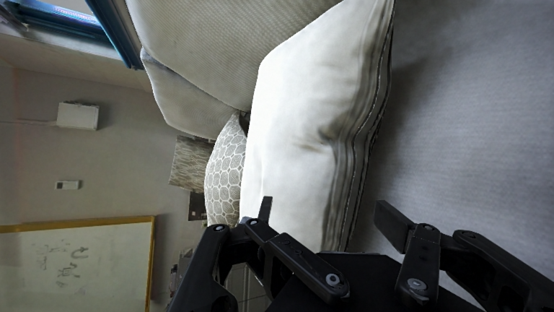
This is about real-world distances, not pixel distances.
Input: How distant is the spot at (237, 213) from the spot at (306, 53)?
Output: 47.0 centimetres
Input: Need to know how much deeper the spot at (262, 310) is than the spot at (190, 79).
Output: 79.4 centimetres
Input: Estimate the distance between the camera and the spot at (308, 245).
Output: 19.5 centimetres
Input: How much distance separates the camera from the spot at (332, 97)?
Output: 17.5 centimetres
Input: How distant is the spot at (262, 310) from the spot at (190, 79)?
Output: 173.7 centimetres
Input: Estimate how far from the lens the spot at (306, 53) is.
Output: 19.2 centimetres
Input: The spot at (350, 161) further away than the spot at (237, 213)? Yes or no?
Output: no
